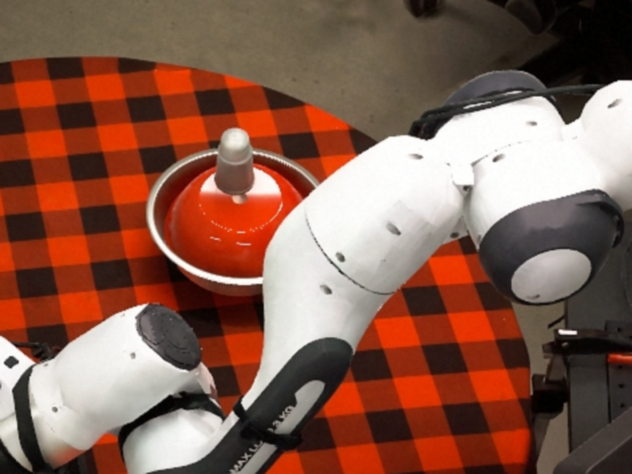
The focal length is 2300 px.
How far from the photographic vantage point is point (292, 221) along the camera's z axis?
6.348 ft

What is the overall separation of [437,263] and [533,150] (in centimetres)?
62.4

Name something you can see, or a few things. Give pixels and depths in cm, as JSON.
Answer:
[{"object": "silver bowl", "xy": [170, 186], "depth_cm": 246.6}, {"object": "light grey shaker", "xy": [237, 172], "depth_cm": 238.7}]

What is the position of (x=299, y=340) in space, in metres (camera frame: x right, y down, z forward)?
(-0.014, 0.087, 1.921)

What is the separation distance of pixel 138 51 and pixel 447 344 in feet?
4.804

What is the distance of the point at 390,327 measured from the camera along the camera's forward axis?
8.008 ft

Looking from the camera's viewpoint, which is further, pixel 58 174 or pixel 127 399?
pixel 58 174

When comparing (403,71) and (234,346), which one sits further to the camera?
(403,71)

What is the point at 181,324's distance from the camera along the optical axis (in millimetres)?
2005

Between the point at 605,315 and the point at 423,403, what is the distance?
0.230 m

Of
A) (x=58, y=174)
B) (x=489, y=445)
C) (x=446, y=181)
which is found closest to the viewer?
(x=446, y=181)

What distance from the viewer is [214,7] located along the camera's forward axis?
3854 mm

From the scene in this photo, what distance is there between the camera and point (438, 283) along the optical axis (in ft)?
8.163

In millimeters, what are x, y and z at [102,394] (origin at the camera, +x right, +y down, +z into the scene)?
(-183, 135, 1971)

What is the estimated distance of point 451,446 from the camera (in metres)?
2.341

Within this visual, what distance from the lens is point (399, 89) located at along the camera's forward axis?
375.8 centimetres

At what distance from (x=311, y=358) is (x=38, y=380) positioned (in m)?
0.253

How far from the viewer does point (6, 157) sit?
8.408 feet
